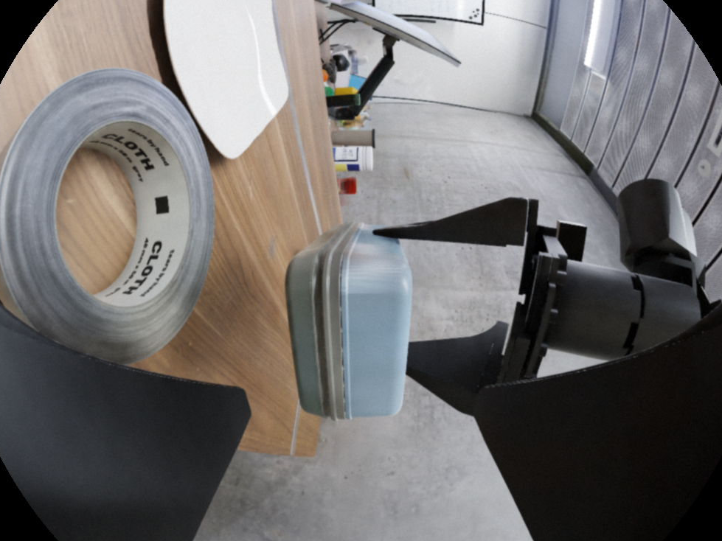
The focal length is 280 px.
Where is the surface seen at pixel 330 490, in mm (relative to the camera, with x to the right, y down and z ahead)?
(-77, 551, 546)

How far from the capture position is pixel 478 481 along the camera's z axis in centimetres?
53.2

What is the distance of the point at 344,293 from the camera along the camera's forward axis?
0.092m

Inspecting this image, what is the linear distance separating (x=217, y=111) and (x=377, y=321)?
0.232 m

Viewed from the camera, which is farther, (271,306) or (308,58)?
(308,58)

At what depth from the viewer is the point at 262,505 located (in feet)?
1.670

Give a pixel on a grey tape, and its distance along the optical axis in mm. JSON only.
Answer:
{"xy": [150, 292], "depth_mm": 115}

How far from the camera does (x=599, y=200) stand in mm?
1259

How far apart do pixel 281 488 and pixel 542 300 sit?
755 mm

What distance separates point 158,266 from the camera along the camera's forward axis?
13.0 centimetres

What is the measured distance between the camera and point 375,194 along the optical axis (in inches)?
50.26

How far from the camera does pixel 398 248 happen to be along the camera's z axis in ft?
0.399

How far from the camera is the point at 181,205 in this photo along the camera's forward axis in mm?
135

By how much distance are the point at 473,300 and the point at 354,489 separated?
686 millimetres

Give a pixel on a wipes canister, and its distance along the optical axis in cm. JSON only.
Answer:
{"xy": [359, 163], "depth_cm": 105.9}

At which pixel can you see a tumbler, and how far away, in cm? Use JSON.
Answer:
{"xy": [362, 138], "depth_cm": 121.7}

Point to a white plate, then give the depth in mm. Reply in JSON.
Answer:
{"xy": [220, 36], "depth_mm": 177}

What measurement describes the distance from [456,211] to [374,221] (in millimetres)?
380

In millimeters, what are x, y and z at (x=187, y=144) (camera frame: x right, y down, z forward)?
(-97, -70, 124)

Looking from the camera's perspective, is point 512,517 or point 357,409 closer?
point 357,409

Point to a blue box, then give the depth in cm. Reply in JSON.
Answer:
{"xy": [324, 263], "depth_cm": 9.4}

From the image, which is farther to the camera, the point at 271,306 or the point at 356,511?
the point at 356,511
